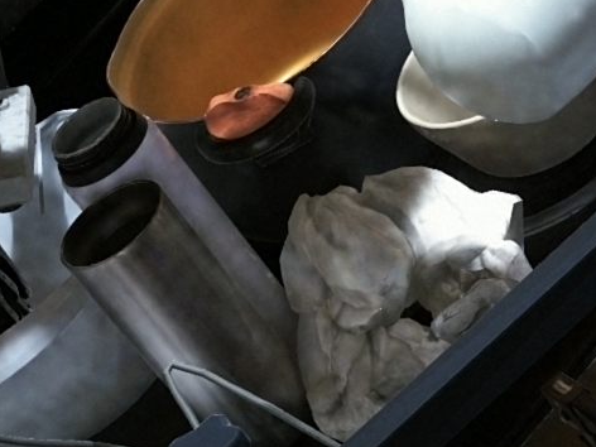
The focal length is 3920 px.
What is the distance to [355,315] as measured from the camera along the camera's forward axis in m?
2.476

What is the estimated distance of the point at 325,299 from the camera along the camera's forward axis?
8.245 ft

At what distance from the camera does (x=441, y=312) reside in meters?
2.439

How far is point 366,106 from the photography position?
264.1cm

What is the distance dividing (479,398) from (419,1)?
0.336 meters

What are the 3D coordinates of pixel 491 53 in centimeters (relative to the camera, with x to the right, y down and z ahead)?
(9.8, -8.6, 199.1)

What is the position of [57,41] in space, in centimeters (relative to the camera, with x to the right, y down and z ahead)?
(-18.0, -13.6, 293.1)

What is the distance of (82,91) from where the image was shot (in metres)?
2.928

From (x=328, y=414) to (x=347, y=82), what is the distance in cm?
25.3

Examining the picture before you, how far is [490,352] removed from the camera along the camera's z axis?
1734mm

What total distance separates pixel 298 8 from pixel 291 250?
1.127 feet

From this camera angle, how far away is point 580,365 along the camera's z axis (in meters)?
2.501

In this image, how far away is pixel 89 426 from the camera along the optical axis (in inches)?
105.29

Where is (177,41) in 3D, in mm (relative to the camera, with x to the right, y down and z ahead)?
(-86, -131, 2806)

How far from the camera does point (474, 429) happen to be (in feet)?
8.050
